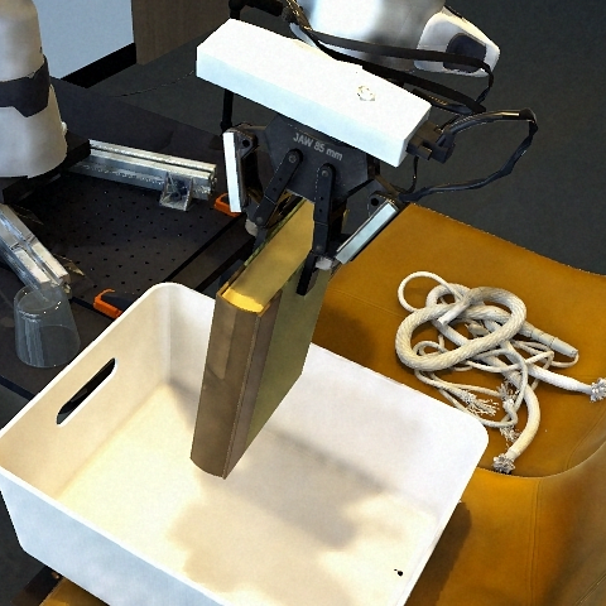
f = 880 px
The distance of the white rope at (534, 419) from the medium white cord at (516, 405) is about 36 millimetres.
The actual length of the drinking glass is close to 101 millimetres.
In this photo, of the short white cord at (472, 400) and the green hardback book, the more distant one is the short white cord.
The drinking glass has a width of 67 millimetres.
